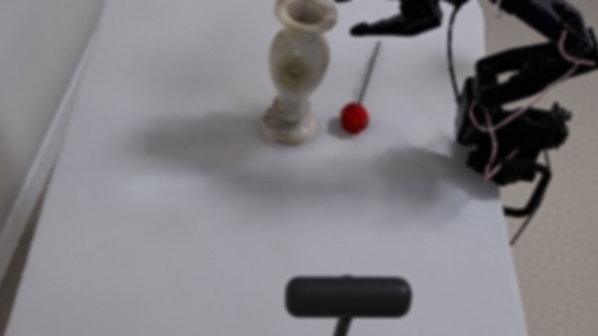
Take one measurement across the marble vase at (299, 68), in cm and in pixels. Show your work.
True span ≈ 6.8 cm
Opposite edges: (268, 65), (325, 72)
Span in pixels = √((325 − 268)² + (72 − 65)²) = 57 px
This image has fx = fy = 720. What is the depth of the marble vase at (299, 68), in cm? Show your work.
Distance = focal length × true span ÷ span in pixels = 720 × 6.8 ÷ 57 = 85.9 cm
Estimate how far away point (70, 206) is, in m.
0.831
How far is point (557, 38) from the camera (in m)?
0.765
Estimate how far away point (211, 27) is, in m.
1.075
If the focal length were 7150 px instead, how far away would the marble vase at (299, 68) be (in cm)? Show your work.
Distance = focal length × true span ÷ span in pixels = 7150 × 6.8 ÷ 57 = 853.0 cm
